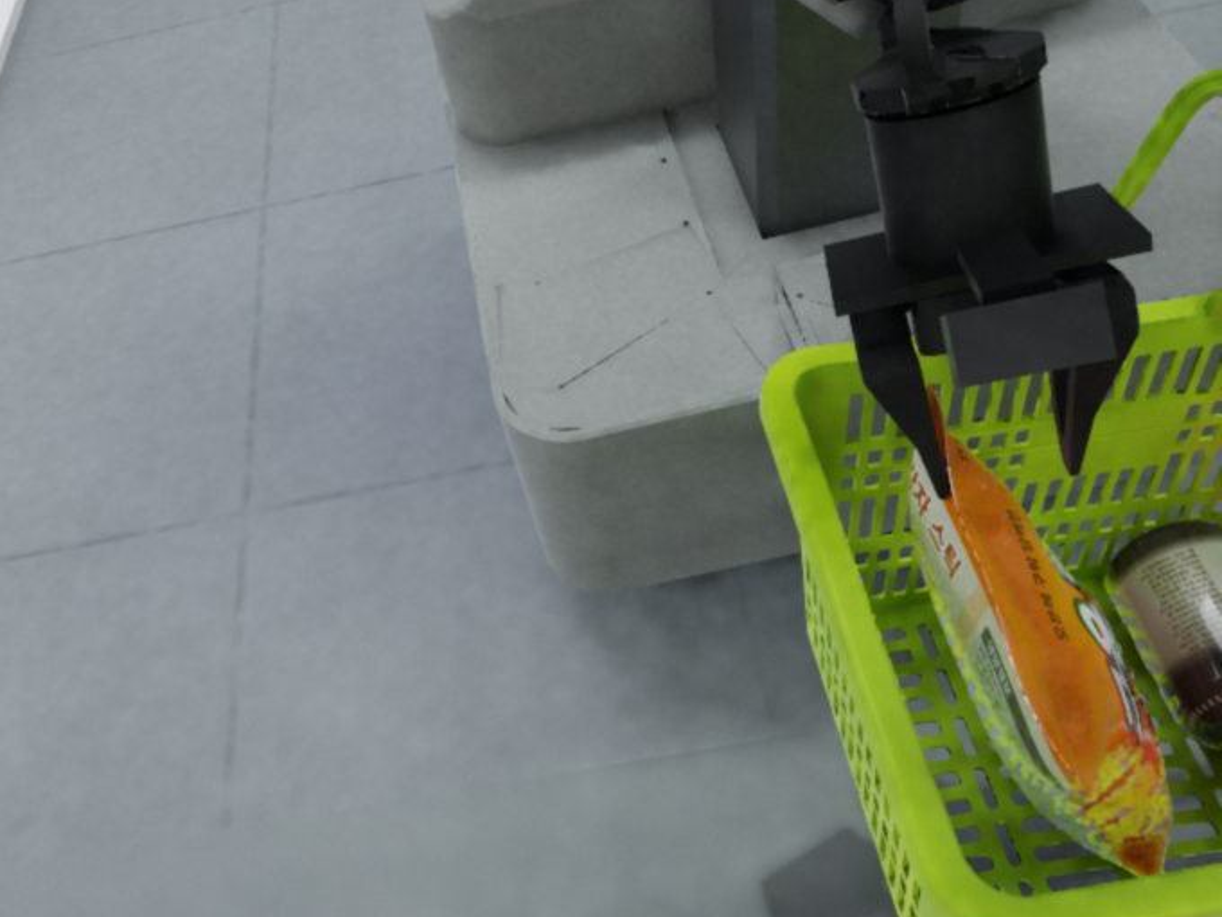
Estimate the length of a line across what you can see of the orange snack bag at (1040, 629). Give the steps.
True size ~ 6.0 cm
Edge pixels: (958, 666), (1097, 604)
Size in the image = sqrt((1097 - 958)**2 + (666 - 604)**2) = 152 px
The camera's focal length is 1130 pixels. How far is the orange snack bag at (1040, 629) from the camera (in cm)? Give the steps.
Depth = focal length * true size / size in the image = 1130 * 6.0 / 152 = 44.6 cm
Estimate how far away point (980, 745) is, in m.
0.57
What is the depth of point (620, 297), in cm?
71.9
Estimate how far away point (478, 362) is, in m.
1.03
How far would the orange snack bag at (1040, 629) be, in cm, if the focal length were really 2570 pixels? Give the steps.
Depth = focal length * true size / size in the image = 2570 * 6.0 / 152 = 101.4 cm
